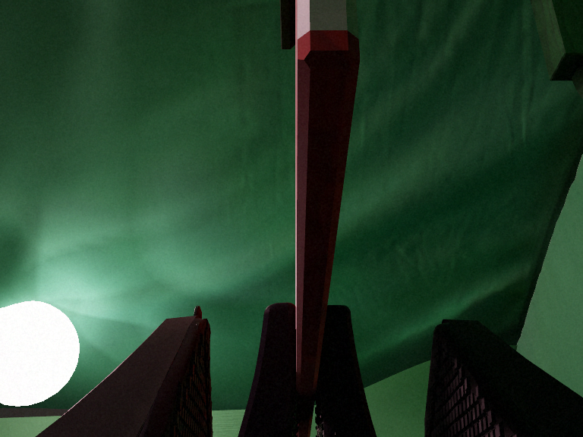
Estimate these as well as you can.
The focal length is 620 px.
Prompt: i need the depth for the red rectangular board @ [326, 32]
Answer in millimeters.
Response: 40 mm

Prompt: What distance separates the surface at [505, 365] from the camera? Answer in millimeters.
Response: 68 mm

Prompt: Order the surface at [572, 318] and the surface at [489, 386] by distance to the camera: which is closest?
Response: The surface at [489, 386]

